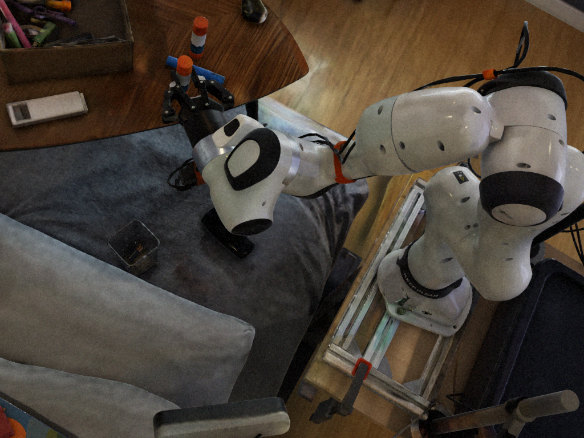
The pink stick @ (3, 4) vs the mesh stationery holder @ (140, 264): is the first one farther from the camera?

nope

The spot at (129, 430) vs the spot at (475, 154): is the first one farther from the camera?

yep

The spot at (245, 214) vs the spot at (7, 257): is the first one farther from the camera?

nope

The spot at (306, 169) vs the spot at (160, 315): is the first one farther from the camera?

nope

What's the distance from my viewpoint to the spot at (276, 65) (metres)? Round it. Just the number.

1.5

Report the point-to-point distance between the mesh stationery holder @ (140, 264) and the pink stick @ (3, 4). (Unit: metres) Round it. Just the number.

0.7

